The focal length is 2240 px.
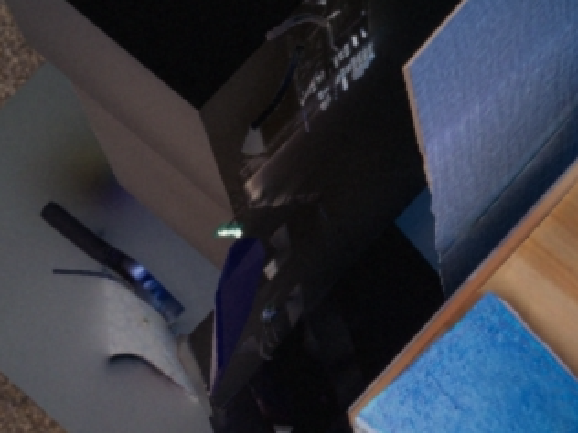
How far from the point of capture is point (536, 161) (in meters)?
1.341

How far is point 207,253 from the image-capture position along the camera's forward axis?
1817mm

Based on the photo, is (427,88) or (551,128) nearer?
(427,88)

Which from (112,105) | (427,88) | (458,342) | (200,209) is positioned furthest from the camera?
(200,209)

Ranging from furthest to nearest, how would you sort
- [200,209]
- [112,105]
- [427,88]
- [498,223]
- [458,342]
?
[200,209] → [112,105] → [498,223] → [458,342] → [427,88]

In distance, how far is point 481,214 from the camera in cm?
131.7

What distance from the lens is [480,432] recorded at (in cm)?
124.0

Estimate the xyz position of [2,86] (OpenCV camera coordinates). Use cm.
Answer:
(-24.4, -11.1, 191.3)

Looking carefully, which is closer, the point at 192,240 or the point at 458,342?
the point at 458,342

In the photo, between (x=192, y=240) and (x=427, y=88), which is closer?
(x=427, y=88)

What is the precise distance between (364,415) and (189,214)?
0.511m

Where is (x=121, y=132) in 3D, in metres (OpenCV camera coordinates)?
(-0.124, -0.062, 1.665)

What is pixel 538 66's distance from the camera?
1.227 metres

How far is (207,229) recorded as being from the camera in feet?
5.660

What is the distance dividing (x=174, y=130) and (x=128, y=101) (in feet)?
0.171

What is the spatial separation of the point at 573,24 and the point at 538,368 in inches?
7.54

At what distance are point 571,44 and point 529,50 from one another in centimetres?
6.2

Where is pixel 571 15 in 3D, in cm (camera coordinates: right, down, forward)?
(15.3, -10.9, 121.7)

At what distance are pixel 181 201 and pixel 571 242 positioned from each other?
0.496 metres

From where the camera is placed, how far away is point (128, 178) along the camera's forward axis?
181.0 centimetres

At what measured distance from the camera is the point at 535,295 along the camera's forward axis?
1.273 metres

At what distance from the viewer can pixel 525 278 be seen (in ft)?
4.188

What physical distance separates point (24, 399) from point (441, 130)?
75.1 cm
